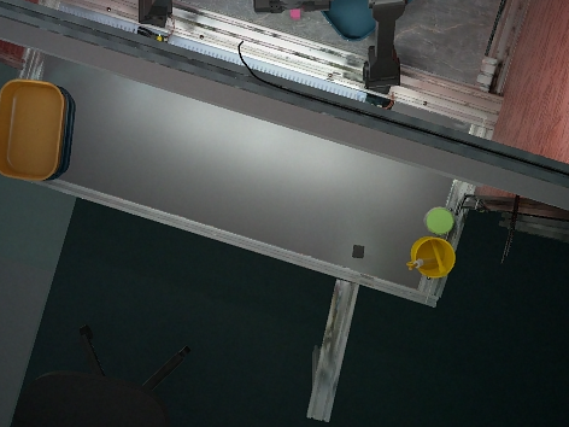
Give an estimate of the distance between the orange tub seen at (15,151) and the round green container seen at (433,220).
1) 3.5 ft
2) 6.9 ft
1)

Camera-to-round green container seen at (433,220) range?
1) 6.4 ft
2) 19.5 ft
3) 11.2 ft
1)

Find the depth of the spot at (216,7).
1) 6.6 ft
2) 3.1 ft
1)

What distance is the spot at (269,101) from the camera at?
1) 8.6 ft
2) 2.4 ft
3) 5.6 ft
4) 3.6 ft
4)

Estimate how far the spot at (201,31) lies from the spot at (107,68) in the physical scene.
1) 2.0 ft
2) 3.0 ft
2)

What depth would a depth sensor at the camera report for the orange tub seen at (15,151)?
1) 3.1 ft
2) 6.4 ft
2)

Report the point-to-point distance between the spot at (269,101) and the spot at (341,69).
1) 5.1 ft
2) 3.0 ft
2)

